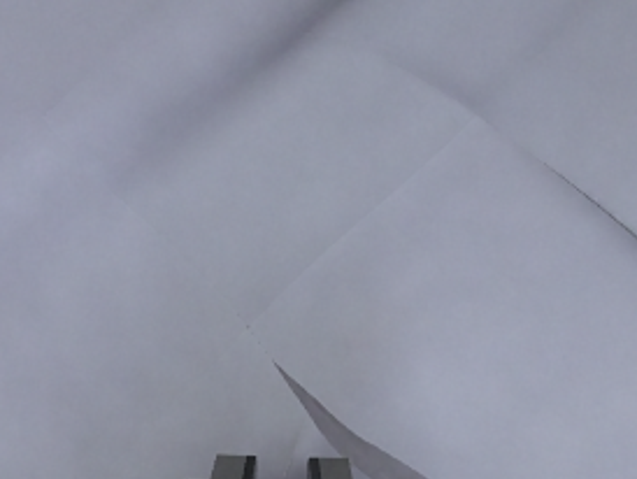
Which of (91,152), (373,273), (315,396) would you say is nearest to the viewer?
(315,396)

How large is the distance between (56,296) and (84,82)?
0.052 meters

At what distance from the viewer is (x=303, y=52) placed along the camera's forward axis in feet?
0.785

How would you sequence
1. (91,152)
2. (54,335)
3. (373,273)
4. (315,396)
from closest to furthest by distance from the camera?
(315,396) < (373,273) < (54,335) < (91,152)

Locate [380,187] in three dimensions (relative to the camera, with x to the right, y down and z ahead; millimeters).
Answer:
(13, -11, 201)

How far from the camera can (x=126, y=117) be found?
0.235 metres

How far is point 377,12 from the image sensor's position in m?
0.231

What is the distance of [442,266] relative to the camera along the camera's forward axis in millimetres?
188

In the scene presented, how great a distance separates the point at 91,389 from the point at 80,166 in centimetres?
6.1

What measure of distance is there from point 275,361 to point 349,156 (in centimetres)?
5.5

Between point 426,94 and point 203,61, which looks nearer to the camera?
point 426,94

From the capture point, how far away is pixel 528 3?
0.702 feet

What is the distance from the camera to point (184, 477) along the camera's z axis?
0.574ft

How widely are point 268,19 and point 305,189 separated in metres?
0.059

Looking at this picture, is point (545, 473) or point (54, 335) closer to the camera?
point (545, 473)

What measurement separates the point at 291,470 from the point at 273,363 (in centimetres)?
2.7

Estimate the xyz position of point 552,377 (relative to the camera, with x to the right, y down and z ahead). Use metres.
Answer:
(0.046, 0.027, 0.178)

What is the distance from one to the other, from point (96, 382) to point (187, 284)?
0.097ft

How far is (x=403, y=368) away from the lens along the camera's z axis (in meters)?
0.168

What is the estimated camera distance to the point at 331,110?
21.9 cm

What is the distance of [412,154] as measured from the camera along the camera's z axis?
204mm

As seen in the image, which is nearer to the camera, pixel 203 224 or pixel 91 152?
pixel 203 224

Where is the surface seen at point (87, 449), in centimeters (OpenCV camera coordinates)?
(-5.0, 4.5, 19.4)
